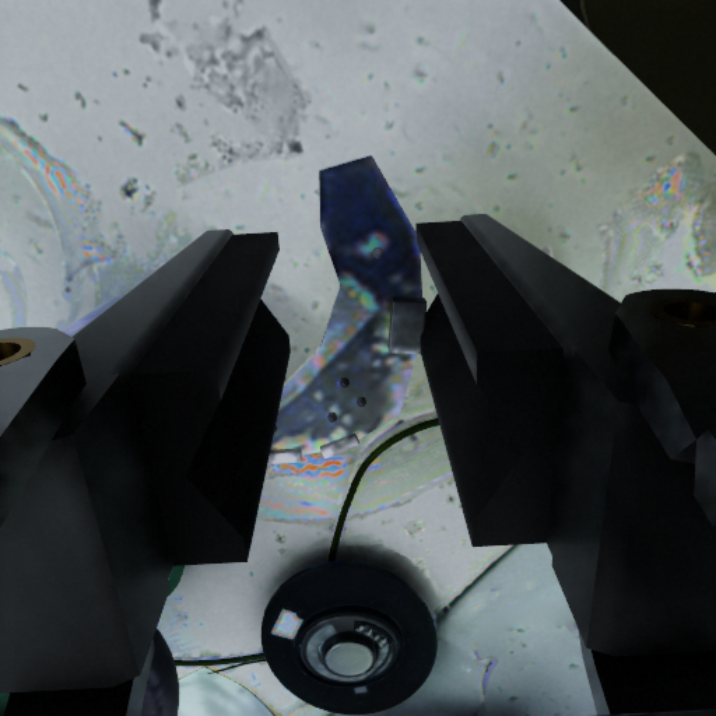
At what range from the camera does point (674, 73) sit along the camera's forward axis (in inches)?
21.45

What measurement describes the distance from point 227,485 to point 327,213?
0.052 m

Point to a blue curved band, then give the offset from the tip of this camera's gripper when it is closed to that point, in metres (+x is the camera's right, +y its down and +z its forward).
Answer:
[385, 246], offset (0.006, -0.007, -0.003)

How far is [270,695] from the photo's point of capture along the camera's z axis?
0.295 meters

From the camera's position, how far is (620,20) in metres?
0.527

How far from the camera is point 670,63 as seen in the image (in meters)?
0.542

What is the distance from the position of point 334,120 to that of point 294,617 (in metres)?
0.192

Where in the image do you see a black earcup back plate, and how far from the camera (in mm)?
(333, 646), 255 mm

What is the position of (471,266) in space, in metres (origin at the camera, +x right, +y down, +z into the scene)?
(0.014, -0.012, 0.078)

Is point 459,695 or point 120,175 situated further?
point 459,695

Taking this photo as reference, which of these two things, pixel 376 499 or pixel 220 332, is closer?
pixel 220 332

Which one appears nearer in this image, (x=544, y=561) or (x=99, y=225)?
(x=99, y=225)

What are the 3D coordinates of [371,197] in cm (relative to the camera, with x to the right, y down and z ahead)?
(0.2, -2.6, 9.9)

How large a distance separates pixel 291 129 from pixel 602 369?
165 millimetres

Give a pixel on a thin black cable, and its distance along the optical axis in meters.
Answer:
[336, 537], 0.253 meters

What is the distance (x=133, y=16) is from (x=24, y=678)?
0.181 meters

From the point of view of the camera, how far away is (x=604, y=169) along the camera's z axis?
0.199 metres

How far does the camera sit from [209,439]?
0.066 metres

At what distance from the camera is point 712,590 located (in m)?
0.049

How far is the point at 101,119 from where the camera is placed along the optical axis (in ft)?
0.620
